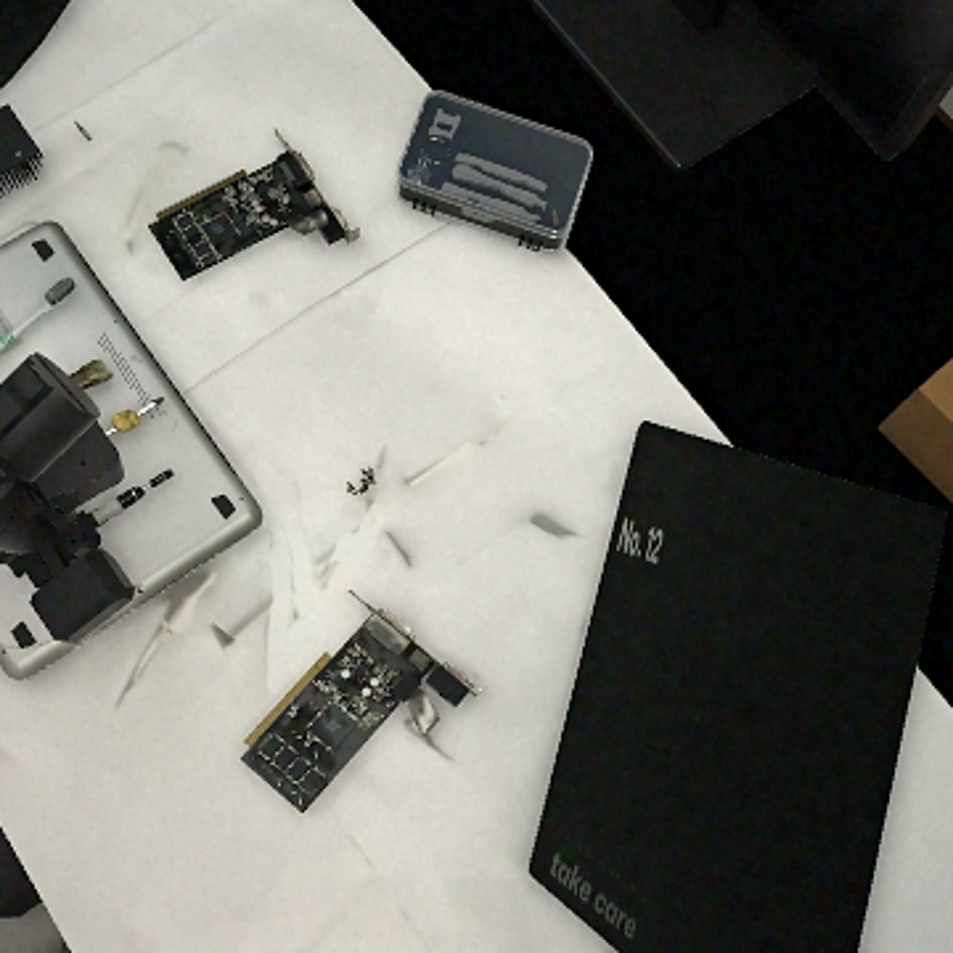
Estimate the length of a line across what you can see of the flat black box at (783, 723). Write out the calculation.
Actual size ~ 25.9 cm
Endpoints: (577, 672), (900, 752)
Apparent size = sqrt((900 - 577)**2 + (752 - 672)**2) = 333 px
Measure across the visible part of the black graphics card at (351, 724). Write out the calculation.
Actual size ~ 15.5 cm
Endpoints: (292, 804), (415, 641)
Apparent size = sqrt((415 - 292)**2 + (804 - 641)**2) = 204 px
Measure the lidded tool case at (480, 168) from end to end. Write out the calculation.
Actual size ~ 15.9 cm
Endpoints: (405, 143), (579, 202)
Apparent size = sqrt((579 - 405)**2 + (202 - 143)**2) = 184 px
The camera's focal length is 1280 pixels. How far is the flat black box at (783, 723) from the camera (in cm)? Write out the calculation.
Depth = focal length * actual size / apparent size = 1280 * 25.9 / 333 = 99.6 cm
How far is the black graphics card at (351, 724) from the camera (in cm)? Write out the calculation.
Depth = focal length * actual size / apparent size = 1280 * 15.5 / 204 = 97.3 cm
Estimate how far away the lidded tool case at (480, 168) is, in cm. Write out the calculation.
Depth = focal length * actual size / apparent size = 1280 * 15.9 / 184 = 110.6 cm
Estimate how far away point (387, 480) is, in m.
1.053
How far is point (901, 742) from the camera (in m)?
1.010
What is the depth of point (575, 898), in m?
0.945
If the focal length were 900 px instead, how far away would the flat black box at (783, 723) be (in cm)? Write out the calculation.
Depth = focal length * actual size / apparent size = 900 * 25.9 / 333 = 70.0 cm
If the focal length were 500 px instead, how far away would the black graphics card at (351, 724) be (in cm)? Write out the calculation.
Depth = focal length * actual size / apparent size = 500 * 15.5 / 204 = 38.0 cm
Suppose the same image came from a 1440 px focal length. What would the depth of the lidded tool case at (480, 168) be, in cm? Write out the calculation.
Depth = focal length * actual size / apparent size = 1440 * 15.9 / 184 = 124.4 cm
